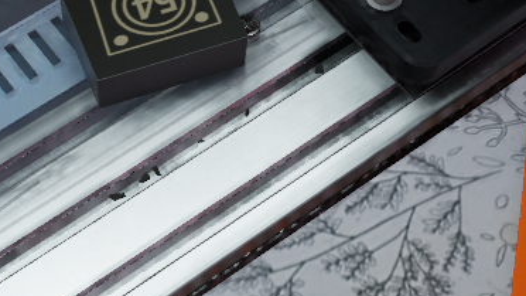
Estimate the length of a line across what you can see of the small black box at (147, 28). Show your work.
Actual span ≈ 6.3 cm
Edge pixels: (76, 52), (233, 1)
Apparent span = √((233 - 76)² + (52 - 1)²) = 165 px
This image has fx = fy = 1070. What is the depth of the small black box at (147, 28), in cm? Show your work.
Depth = focal length × actual span / apparent span = 1070 × 6.3 / 165 = 40.9 cm
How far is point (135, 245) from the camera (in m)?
0.386
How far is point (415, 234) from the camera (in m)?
0.395
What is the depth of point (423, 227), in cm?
39.6
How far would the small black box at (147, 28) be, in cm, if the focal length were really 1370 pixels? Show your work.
Depth = focal length × actual span / apparent span = 1370 × 6.3 / 165 = 52.3 cm
